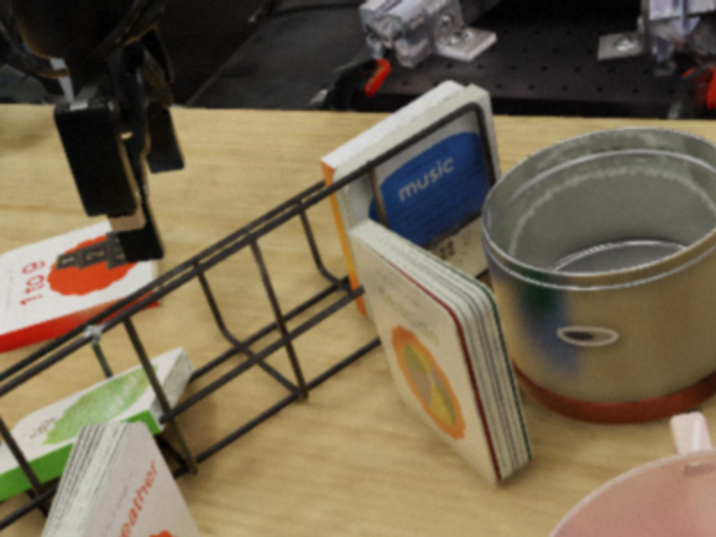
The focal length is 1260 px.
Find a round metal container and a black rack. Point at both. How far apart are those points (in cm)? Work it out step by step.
Round metal container: pixel (663, 247), depth ~ 61.3 cm
Black rack: pixel (124, 317), depth ~ 53.1 cm
Gap in the image plane ~ 25.0 cm
Depth gap = 61.3 - 53.1 = 8.2 cm
Straight-line distance = sqrt(gap in the image plane**2 + depth gap**2) = sqrt(25.0**2 + 8.2**2) = 26.3 cm
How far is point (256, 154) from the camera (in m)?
0.838
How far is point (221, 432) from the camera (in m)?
0.635
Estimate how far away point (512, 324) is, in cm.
56.5
